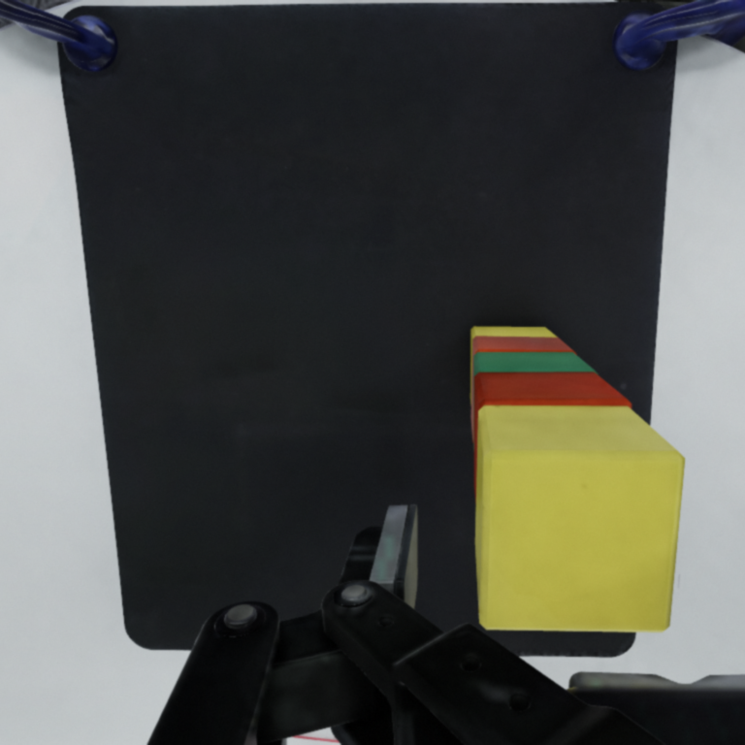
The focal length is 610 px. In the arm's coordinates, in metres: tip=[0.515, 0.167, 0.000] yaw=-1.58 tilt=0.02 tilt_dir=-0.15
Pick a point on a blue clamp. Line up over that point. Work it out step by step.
Blue clamp: at (94, 45)
Spot straight below the gripper: (554, 466)
Offset right in the picture ≈ -0.243 m
Offset up in the picture ≈ 0.190 m
Picture right, in the arm's axes = (cos(yaw), sin(yaw)) = (cos(-1.58), sin(-1.58)) = (-0.009, -1.000)
Picture up, in the arm's axes = (-sin(yaw), cos(yaw)) = (1.000, -0.009)
Move = offset right × picture right + offset up × picture up = -0.243 × (-0.009, -1.000) + 0.190 × (1.000, -0.009) = (0.192, 0.241) m
Target = tip + move = (0.515, 0.167) + (0.192, 0.241) = (0.707, 0.408) m
Length of the move = √(0.192² + 0.241²) = 0.308 m
Lined up before moving (within 0.02 m)? 0.308 ≥ 0.02, so no
